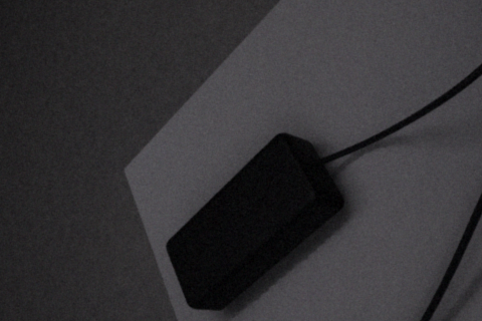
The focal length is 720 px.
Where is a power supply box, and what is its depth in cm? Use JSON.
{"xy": [276, 195], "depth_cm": 45.5}
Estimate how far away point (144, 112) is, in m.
1.709
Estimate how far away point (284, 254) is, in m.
0.476
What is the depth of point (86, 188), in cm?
182.4
